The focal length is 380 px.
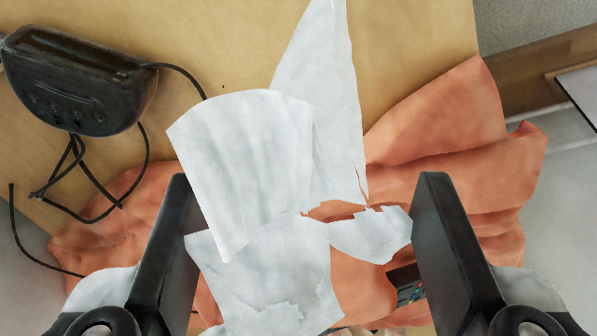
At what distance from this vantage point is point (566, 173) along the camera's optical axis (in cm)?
100.4

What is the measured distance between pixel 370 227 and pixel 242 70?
230 mm

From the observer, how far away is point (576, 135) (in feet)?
3.469

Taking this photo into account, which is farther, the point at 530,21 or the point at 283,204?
the point at 530,21

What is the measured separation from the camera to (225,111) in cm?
7.6

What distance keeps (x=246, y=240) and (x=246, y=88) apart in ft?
0.824

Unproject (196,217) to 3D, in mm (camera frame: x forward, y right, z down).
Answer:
(95, -25, 12)

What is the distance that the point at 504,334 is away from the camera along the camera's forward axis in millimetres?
62

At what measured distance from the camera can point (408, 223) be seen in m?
0.103

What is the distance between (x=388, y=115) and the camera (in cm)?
31.6

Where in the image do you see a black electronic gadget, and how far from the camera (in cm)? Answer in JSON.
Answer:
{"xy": [39, 76], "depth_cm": 26.0}

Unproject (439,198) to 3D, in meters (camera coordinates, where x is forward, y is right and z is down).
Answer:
(0.088, 0.033, 0.007)

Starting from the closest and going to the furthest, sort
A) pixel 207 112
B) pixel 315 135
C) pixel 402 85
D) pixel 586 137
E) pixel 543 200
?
pixel 207 112 < pixel 315 135 < pixel 402 85 < pixel 543 200 < pixel 586 137

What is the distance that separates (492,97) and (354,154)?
6.53 inches

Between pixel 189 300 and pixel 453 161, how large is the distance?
28.4 cm

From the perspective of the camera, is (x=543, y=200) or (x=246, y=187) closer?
(x=246, y=187)

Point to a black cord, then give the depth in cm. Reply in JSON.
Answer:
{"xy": [72, 137], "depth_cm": 32.4}

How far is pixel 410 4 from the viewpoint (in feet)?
0.870

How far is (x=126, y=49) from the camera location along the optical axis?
0.965 feet

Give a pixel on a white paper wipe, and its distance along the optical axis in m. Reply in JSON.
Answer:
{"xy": [252, 135], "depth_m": 0.081}
